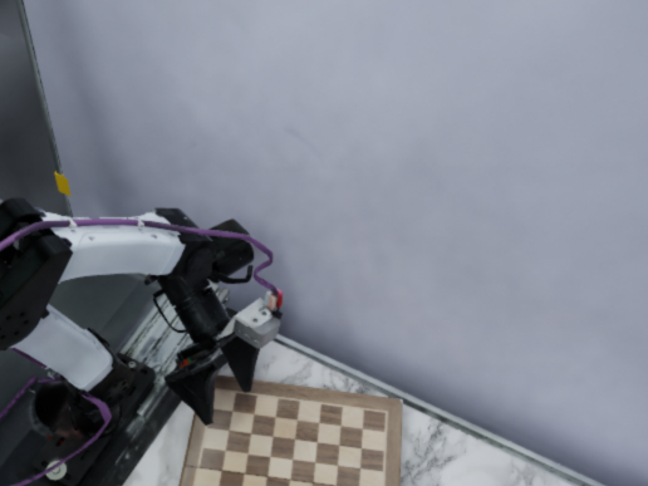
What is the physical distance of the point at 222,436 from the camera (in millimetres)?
1092

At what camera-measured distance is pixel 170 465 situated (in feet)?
3.56

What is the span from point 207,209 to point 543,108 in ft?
1.76

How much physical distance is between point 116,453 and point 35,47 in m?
0.57

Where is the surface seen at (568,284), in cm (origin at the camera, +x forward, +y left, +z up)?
(94.2, -28.4, -4.8)

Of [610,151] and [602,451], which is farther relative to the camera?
[602,451]

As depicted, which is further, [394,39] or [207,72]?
[207,72]

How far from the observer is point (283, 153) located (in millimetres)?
1006

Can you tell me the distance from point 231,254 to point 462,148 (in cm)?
33.7

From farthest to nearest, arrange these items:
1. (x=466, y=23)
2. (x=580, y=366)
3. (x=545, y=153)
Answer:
(x=580, y=366), (x=545, y=153), (x=466, y=23)

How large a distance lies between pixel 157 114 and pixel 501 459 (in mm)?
676

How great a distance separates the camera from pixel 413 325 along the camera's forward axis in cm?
112.9

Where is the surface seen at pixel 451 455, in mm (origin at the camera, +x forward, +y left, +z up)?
(1135, -180, -300)

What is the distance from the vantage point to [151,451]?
43.17 inches

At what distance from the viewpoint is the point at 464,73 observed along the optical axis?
808 mm

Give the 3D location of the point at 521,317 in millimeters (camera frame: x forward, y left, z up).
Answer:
(1016, -248, -93)

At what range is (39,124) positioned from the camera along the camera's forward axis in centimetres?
148.2

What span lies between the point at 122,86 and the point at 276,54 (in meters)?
0.27

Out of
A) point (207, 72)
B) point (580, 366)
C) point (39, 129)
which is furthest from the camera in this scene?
point (39, 129)

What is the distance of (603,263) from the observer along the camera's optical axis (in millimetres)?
897

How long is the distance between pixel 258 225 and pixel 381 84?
0.34m

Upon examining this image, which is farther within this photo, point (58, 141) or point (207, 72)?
point (58, 141)

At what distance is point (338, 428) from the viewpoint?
1.12 metres
